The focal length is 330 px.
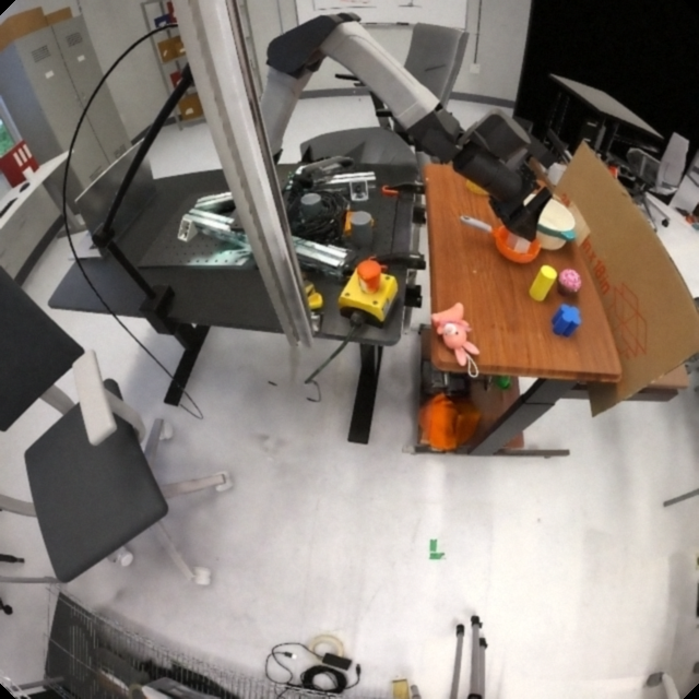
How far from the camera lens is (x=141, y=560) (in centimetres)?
92.7

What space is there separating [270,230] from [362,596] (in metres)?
1.084

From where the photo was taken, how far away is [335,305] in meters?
0.591

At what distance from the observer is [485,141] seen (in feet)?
1.234

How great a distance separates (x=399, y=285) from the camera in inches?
23.82

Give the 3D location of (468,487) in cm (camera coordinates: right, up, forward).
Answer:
(41.4, -48.2, 104.6)

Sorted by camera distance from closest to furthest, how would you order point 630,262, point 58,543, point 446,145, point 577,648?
point 446,145 → point 630,262 → point 58,543 → point 577,648

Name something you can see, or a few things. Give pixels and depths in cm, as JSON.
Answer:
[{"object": "gray cylinder", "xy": [360, 240], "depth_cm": 63.1}, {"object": "emergency stop button box", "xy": [368, 295], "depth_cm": 52.5}, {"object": "orange plastic pan", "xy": [534, 247], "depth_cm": 56.6}, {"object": "blue block", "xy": [564, 324], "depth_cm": 45.2}, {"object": "pink plush bunny", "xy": [450, 326], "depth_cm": 45.4}, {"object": "chair", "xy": [108, 483], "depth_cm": 64.0}]

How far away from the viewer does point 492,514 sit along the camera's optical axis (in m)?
0.986

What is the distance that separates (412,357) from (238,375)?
0.717m

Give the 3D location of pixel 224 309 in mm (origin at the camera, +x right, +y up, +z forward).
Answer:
(-240, 76, 606)

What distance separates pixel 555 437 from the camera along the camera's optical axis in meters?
1.103

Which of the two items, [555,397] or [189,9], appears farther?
[555,397]

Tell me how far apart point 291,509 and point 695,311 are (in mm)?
1198

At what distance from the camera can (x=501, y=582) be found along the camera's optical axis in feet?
2.803

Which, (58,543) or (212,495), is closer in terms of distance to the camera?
(58,543)

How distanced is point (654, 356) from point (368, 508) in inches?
37.16

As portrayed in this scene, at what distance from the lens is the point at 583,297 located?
0.515 m
